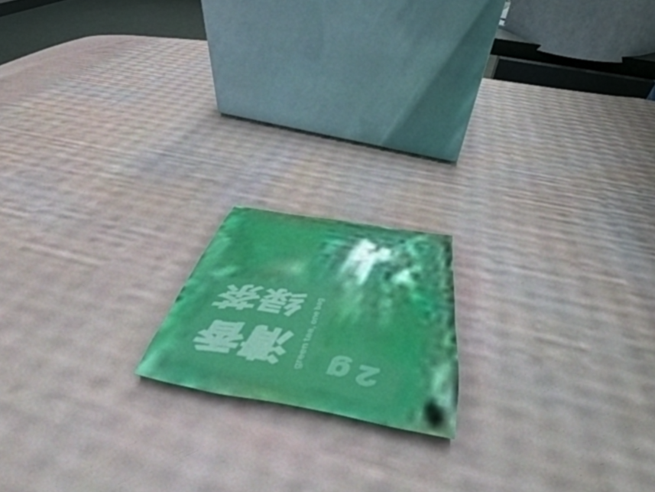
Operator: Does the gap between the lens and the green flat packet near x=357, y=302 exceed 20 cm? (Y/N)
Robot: N.
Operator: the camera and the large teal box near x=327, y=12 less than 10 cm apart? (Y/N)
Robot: N.
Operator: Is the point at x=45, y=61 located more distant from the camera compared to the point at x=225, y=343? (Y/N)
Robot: Y.
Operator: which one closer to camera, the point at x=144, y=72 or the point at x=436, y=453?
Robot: The point at x=436, y=453.
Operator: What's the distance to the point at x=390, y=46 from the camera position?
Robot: About 20.2 cm.
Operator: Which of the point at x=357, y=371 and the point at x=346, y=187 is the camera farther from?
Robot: The point at x=346, y=187.
